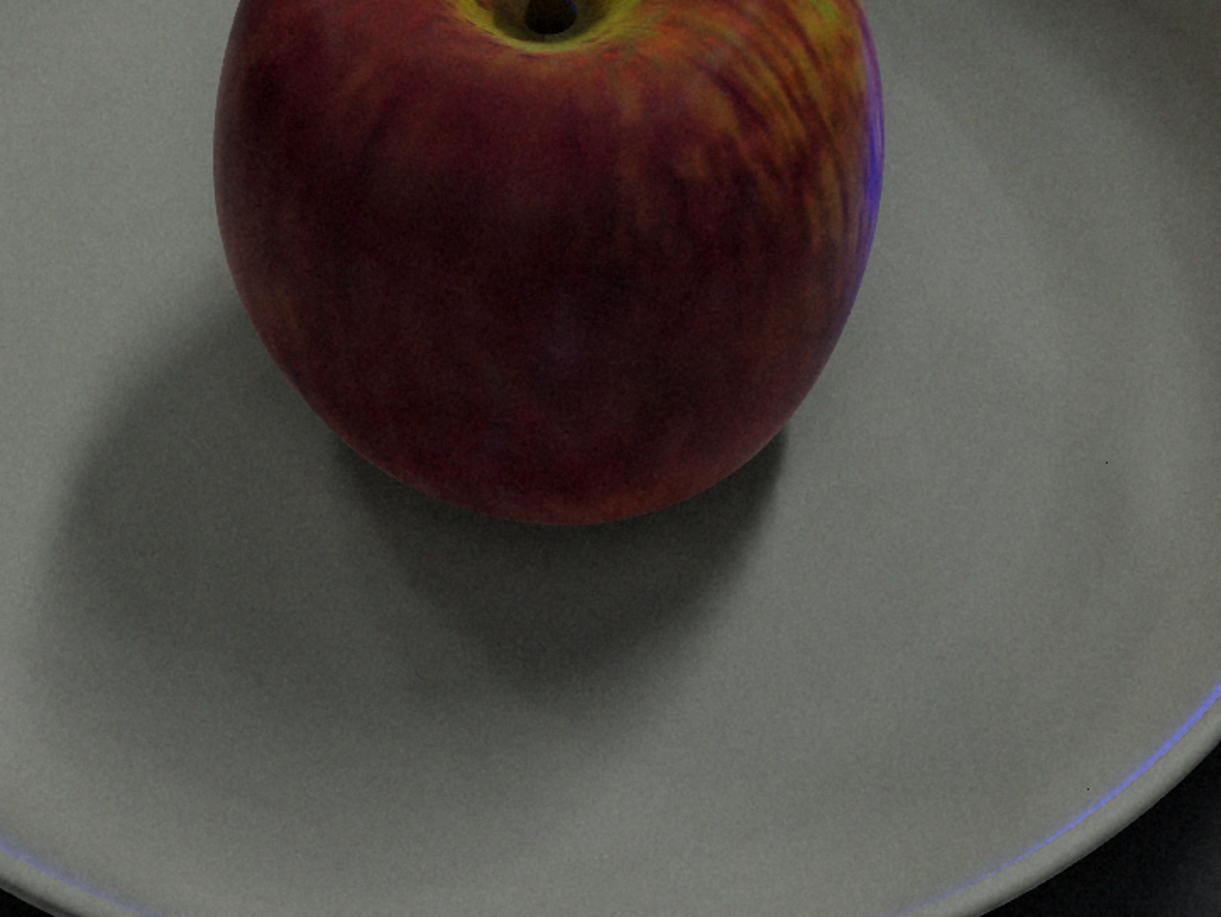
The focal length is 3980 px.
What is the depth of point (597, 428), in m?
0.406
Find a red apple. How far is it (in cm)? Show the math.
Pixel: (631, 274)
Endpoints: (213, 138), (880, 199)
Size in pixels = sqrt((880 - 213)^2 + (199 - 138)^2) = 670 px
Actual size: about 6.9 cm
Distance = focal length * actual size / size in pixels = 3980 * 6.9 / 670 = 41.0 cm
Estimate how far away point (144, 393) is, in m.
0.448
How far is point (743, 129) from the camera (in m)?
0.391
